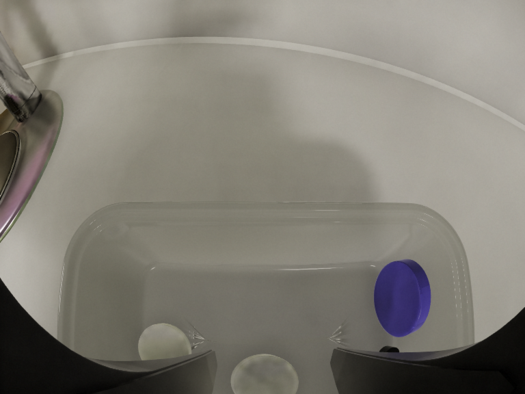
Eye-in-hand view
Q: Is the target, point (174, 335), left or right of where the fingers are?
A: left
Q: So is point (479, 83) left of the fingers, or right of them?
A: right
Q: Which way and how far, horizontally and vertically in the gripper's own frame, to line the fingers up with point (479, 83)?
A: right 9.4 inches, up 6.9 inches
